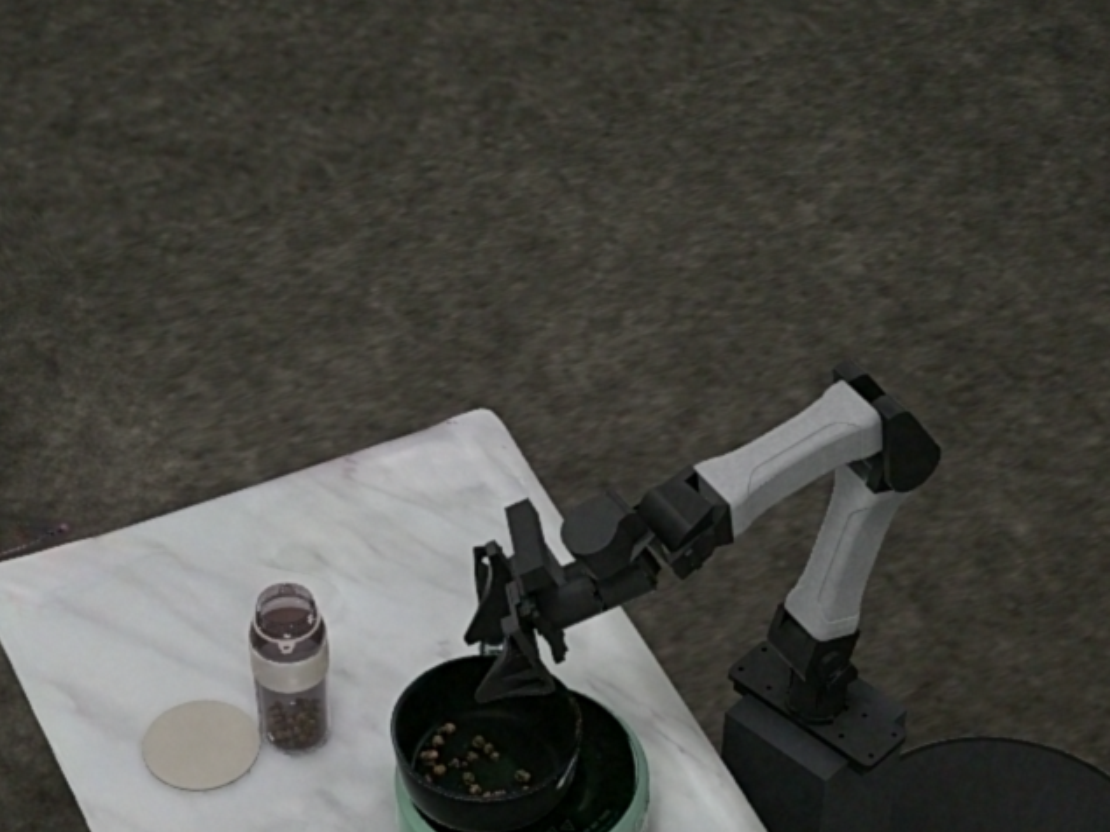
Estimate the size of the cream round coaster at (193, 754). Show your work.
True size ≈ 12.7 cm
Edges: (141, 746), (260, 746)
Apparent size = 260 - 141 = 119 px
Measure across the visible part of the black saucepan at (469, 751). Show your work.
True size ≈ 19.6 cm
Edges: (404, 787), (573, 696)
Apparent size = √((573 - 404)² + (787 - 696)²) = 192 px
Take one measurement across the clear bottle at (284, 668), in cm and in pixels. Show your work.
True size ≈ 7.9 cm
Edges: (252, 669), (328, 667)
Apparent size = √((328 - 252)² + (669 - 667)²) = 76 px
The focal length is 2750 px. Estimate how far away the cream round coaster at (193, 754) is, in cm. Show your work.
Depth = focal length · true size / apparent size = 2750 · 12.7 / 119 = 293.5 cm
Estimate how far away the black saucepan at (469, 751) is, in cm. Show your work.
Depth = focal length · true size / apparent size = 2750 · 19.6 / 192 = 280.7 cm
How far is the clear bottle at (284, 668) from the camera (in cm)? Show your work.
Depth = focal length · true size / apparent size = 2750 · 7.9 / 76 = 285.9 cm
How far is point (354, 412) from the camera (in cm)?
437.1
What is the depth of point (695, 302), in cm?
455.8
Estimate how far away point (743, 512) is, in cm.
261.3
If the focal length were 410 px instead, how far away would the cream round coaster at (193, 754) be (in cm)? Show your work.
Depth = focal length · true size / apparent size = 410 · 12.7 / 119 = 43.8 cm
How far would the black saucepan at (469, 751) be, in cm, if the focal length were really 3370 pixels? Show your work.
Depth = focal length · true size / apparent size = 3370 · 19.6 / 192 = 344.0 cm
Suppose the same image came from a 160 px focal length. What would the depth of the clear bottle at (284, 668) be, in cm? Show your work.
Depth = focal length · true size / apparent size = 160 · 7.9 / 76 = 16.6 cm
